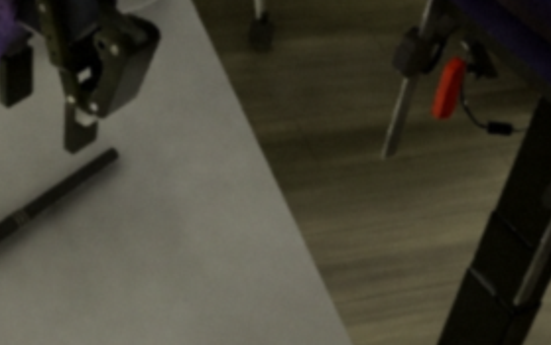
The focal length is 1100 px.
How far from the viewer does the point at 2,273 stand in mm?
654

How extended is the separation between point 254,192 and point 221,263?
0.227ft

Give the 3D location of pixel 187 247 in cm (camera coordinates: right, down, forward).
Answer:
(-5.5, 4.7, 69.1)

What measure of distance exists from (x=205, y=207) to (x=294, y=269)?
74 mm

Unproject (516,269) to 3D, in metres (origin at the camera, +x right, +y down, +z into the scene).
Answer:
(0.256, 0.102, 1.176)

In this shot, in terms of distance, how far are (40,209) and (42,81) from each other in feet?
0.444

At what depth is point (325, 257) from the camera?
1.879 m

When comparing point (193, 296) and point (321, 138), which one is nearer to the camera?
point (193, 296)

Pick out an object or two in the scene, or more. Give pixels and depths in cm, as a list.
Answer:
- office chair (262,34): 224.1 cm
- black pen (79,174): 70.9 cm

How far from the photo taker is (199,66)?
82.5 cm

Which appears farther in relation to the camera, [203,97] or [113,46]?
[203,97]

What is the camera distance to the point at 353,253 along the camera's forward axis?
189.5 centimetres

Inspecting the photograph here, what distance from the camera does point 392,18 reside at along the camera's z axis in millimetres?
2423

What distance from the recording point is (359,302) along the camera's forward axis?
181.7cm

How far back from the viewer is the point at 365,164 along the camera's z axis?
2.064m

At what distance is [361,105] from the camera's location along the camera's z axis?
2.189 meters

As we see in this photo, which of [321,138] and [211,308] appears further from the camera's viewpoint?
[321,138]

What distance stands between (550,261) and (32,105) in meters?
0.623
